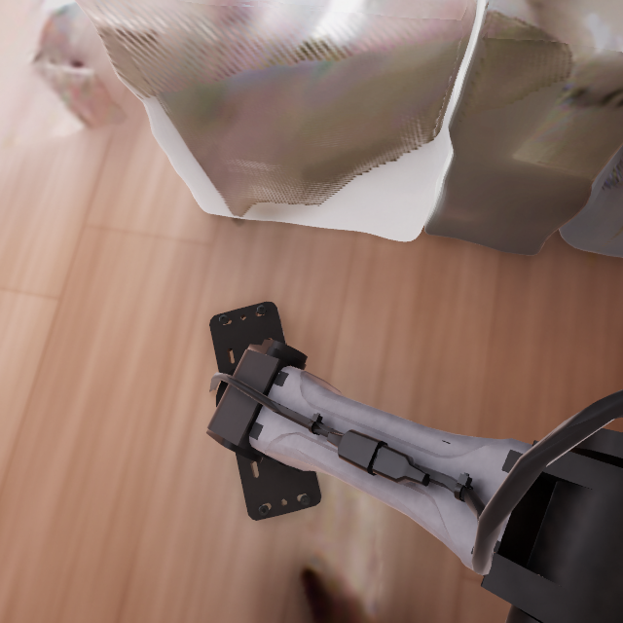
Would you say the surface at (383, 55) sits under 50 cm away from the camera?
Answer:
yes
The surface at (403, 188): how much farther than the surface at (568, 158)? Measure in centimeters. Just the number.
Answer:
6.5
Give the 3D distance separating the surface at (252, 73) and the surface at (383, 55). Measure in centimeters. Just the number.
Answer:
8.5
